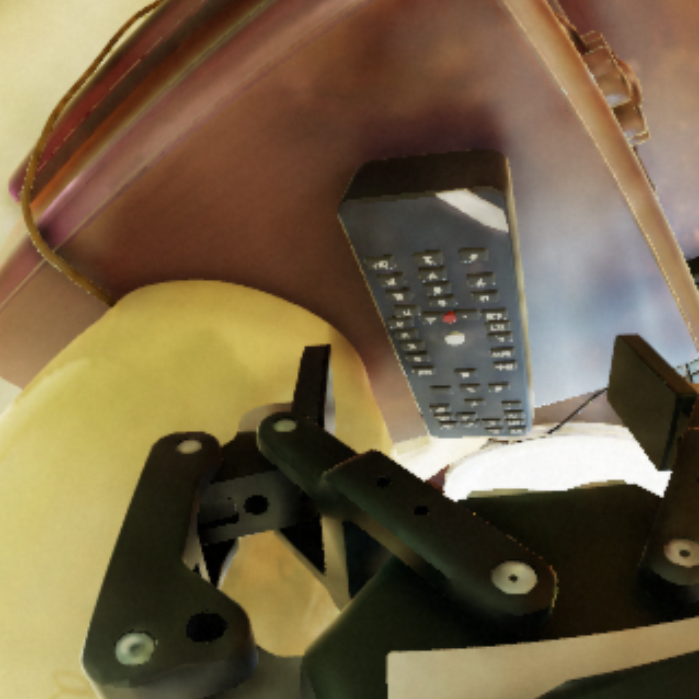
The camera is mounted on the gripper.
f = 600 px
Pixel (548, 55) appears at a camera distance of fifteen centimetres.
Of the pair the black remote control at (417, 209) and the brown cable at (64, 268), the one farther out is the brown cable.
The distance between the lens and pixel (86, 176) is twenty-two centimetres.
Pixel (88, 198) appears at a camera distance of twenty-two centimetres.
Of pixel (283, 509) and pixel (693, 544), the one with the larger depth is pixel (283, 509).
The additional distance from the camera to pixel (526, 478), beyond pixel (97, 461), is forty-six centimetres.
The black remote control at (417, 209) lies at a distance from pixel (548, 55) of about six centimetres.
The vector from the brown cable at (64, 268) to pixel (88, 198) has a length of four centimetres.
